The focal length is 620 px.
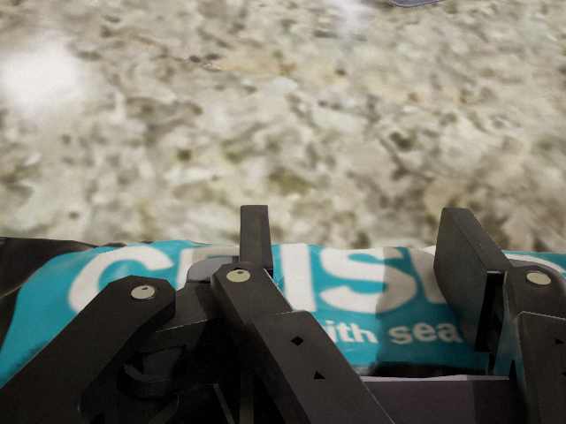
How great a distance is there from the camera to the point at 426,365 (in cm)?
14.5

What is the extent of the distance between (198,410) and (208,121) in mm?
141

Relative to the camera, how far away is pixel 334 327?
0.15m

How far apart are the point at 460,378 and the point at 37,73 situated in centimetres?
22.4

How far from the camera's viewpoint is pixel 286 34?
0.29 m

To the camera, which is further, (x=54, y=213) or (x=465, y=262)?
(x=54, y=213)

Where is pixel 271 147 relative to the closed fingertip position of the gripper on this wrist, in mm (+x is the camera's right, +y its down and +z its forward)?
(-24, -33, 72)

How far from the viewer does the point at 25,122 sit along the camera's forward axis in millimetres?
244

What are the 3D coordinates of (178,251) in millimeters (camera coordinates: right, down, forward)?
(-31, 12, 181)

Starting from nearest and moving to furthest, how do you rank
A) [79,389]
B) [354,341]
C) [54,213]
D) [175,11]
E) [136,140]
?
[79,389]
[354,341]
[54,213]
[136,140]
[175,11]

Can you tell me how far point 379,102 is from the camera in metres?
0.27

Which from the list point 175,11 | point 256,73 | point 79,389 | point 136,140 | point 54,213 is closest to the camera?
point 79,389

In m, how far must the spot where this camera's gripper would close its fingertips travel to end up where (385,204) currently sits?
0.06

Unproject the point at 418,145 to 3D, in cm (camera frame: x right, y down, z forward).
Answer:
(5.5, -2.7, 25.2)

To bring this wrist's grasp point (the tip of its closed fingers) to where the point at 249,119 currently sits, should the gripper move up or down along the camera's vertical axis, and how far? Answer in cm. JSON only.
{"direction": "up", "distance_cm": 4.5}

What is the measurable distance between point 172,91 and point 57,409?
191 mm

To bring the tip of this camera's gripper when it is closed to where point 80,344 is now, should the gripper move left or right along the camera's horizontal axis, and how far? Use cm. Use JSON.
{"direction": "left", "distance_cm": 5.2}

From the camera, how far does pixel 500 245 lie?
0.23 metres

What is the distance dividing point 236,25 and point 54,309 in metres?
0.17

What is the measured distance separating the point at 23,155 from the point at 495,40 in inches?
8.64

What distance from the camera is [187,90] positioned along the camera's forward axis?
0.857ft

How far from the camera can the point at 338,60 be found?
0.28m

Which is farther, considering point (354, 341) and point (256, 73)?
point (256, 73)

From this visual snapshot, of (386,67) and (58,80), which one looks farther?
(386,67)

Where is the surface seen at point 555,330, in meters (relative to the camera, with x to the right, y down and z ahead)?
(0.045, 0.020, 0.102)

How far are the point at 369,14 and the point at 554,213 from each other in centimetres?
13.3

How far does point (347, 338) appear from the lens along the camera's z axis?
0.15 m
